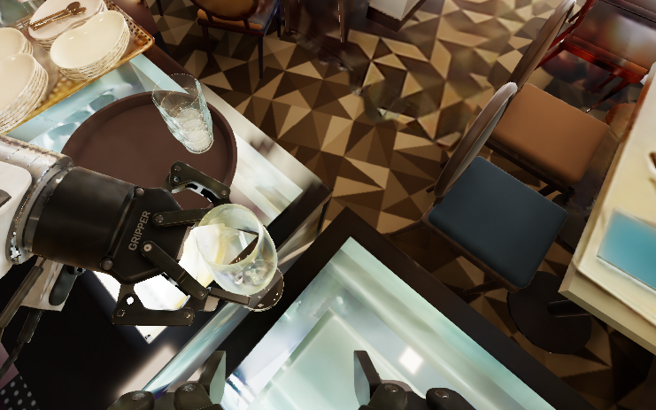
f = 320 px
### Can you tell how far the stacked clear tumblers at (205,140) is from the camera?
approx. 58.8 centimetres

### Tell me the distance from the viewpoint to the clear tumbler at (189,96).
approx. 54.8 centimetres

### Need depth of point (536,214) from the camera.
approx. 149.9 centimetres

